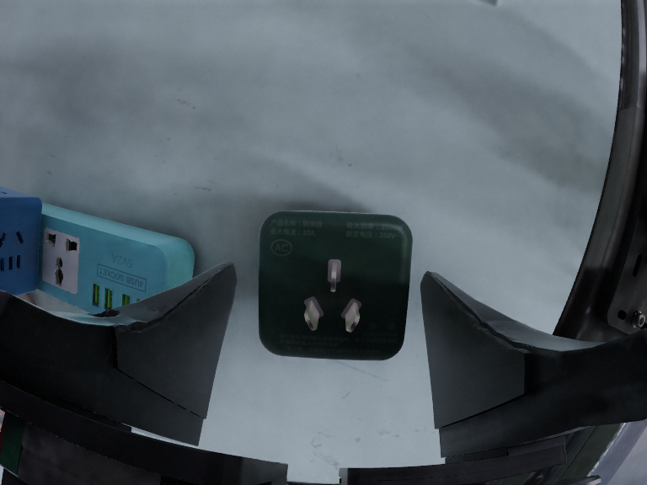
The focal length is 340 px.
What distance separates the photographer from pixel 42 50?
173mm

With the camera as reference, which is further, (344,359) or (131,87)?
(131,87)

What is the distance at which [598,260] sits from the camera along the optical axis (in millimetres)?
173

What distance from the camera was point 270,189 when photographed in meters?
0.176

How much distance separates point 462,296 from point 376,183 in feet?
0.280

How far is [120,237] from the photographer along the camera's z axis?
0.151 metres

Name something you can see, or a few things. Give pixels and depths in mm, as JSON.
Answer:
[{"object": "dark green cube plug adapter", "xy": [339, 310], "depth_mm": 121}]

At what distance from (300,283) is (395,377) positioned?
103mm

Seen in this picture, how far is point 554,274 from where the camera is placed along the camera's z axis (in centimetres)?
17.3

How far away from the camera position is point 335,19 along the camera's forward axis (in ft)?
0.541

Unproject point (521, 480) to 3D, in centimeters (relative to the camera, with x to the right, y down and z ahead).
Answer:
(15.7, 18.9, 18.7)

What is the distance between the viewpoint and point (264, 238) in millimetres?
120

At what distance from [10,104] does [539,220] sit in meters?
0.405

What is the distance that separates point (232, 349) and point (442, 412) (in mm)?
126

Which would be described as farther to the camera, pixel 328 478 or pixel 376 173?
pixel 328 478

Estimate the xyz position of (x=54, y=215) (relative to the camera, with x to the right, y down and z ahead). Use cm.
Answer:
(-16.3, -1.7, 15.8)

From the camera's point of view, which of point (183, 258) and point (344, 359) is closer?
point (344, 359)

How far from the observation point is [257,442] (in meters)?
0.193
